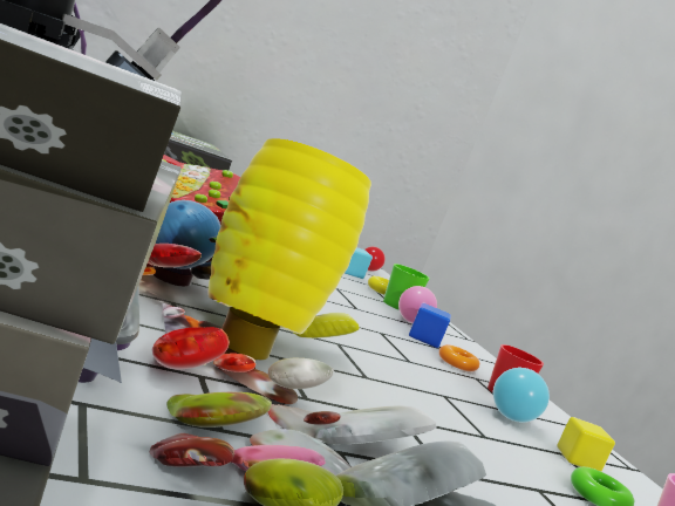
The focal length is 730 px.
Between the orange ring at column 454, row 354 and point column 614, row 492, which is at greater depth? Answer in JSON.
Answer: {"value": "orange ring at column 454, row 354"}
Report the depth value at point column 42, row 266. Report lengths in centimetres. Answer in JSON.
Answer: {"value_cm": 22.0}
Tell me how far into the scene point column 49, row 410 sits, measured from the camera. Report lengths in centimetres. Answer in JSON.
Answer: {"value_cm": 22.3}
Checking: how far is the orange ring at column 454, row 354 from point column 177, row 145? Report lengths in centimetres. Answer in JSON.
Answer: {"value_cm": 49.8}
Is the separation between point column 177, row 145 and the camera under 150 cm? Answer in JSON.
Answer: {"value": true}
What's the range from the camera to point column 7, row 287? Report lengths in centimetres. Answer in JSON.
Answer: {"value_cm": 22.0}
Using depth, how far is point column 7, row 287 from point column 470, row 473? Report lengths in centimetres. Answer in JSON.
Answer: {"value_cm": 24.7}
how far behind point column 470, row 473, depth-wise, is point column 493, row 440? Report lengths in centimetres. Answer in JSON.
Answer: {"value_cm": 18.2}
